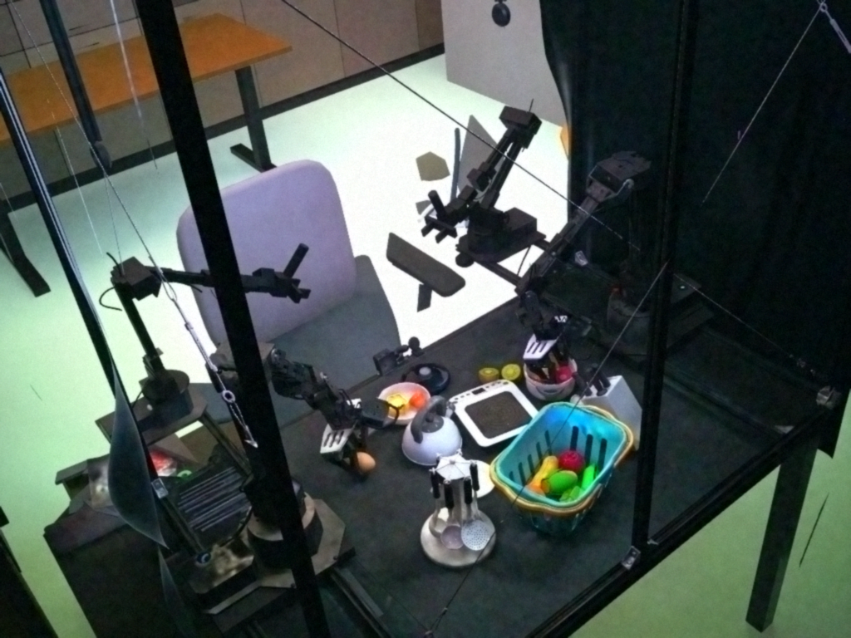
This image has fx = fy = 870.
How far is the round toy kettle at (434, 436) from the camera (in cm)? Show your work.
Actual span ≈ 14.8 cm
Opposite edges: (413, 465), (455, 409)
Span in the image = √((455 - 413)² + (465 - 409)²) = 70 px
Depth = focal length × actual span / span in the image = 870 × 14.8 / 70 = 183.9 cm
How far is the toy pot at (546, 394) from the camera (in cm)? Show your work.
Actual span ≈ 10.3 cm
Opposite edges: (526, 379), (570, 392)
Span in the image = √((570 - 526)² + (392 - 379)²) = 46 px
Depth = focal length × actual span / span in the image = 870 × 10.3 / 46 = 194.8 cm
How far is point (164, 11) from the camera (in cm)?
62.2
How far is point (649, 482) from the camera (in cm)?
143.3
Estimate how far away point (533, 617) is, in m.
1.485
